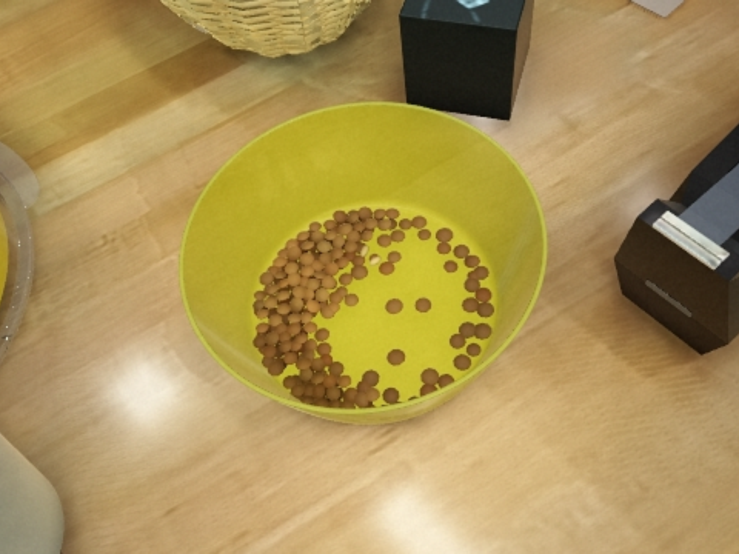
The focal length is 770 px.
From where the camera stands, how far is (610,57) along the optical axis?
0.342 meters

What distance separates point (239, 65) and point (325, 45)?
0.138ft

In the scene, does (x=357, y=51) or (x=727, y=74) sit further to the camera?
(x=357, y=51)

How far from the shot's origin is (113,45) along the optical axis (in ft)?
1.245

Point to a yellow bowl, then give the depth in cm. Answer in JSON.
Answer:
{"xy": [348, 168], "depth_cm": 29.8}

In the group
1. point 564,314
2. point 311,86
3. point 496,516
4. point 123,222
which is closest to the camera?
point 496,516

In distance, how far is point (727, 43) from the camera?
0.339m

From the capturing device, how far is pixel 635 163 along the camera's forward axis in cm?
31.1

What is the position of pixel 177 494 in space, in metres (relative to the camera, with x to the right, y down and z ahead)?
(-0.065, 0.074, 0.260)

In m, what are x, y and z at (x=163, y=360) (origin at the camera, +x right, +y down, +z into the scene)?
(-0.077, 0.031, 0.287)

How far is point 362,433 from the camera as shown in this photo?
0.867 ft

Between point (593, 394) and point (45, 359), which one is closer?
point (593, 394)

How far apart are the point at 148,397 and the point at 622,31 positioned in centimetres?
26.0

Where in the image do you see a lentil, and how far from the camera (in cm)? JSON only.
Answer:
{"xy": [354, 223], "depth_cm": 30.3}

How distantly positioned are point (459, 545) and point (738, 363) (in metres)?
0.115

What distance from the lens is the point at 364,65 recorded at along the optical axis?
35.5 centimetres

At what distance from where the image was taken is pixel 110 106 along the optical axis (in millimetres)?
358

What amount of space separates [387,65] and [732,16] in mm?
158

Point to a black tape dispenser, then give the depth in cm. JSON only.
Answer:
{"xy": [676, 274], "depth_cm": 23.2}

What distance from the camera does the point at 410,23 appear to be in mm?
297
